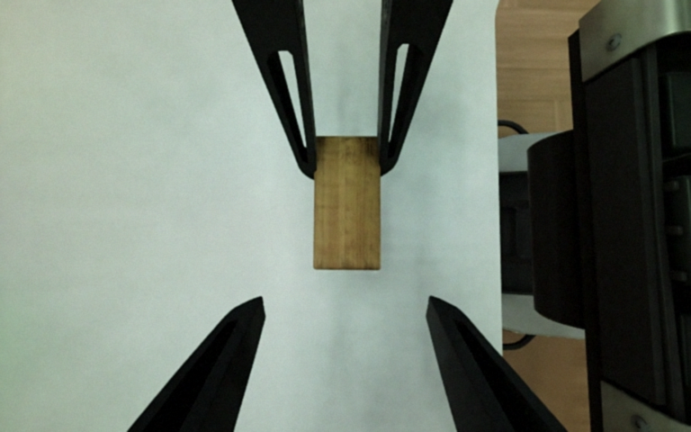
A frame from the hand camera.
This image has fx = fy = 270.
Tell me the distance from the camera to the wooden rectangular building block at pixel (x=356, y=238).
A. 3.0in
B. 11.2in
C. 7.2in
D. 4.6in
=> D
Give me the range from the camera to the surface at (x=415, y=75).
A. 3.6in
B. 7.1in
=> A
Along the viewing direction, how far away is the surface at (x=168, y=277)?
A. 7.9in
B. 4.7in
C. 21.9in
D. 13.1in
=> A
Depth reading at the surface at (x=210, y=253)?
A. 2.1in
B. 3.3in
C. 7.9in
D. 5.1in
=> C
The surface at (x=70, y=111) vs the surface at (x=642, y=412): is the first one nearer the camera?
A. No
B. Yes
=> A
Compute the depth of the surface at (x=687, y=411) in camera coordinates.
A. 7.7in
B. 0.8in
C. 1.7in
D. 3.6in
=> A
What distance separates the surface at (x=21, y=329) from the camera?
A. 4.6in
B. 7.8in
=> B
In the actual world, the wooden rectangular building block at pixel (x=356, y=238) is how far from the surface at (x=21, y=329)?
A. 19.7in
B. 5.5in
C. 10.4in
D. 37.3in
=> C
